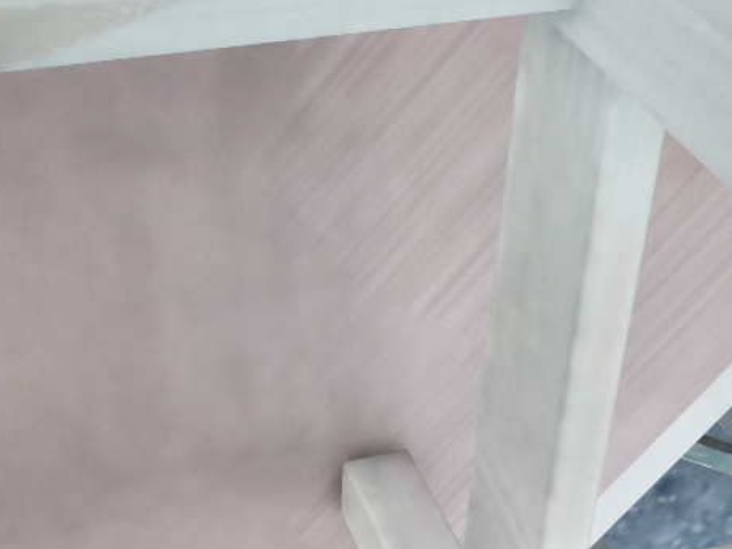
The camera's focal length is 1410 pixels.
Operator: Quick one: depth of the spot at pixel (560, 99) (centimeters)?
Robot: 37 centimeters.
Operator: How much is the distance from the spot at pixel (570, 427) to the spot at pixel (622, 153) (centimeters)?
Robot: 9 centimeters.
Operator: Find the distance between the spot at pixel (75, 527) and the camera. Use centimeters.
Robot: 56 centimeters.
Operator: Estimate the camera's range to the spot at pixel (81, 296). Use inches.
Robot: 20 inches.
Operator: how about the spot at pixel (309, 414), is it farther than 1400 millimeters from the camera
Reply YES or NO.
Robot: NO.
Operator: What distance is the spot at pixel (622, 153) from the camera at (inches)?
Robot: 14 inches.
